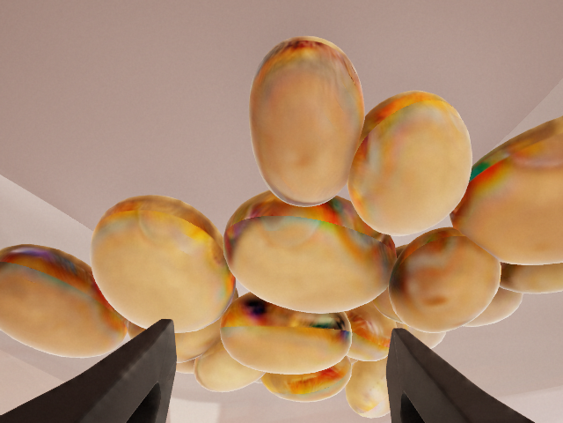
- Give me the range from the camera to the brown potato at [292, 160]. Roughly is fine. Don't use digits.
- Fifteen centimetres
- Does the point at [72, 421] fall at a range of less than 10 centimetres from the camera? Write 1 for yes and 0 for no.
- 1
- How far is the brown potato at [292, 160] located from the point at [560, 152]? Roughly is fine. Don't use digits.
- Nine centimetres
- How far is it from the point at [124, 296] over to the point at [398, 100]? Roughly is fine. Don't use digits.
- Thirteen centimetres
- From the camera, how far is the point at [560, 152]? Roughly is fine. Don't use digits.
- Fifteen centimetres
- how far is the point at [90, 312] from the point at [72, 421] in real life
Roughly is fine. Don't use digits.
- Twenty centimetres
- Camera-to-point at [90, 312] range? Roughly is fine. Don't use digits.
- Twenty-five centimetres
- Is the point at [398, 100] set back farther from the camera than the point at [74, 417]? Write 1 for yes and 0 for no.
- 1
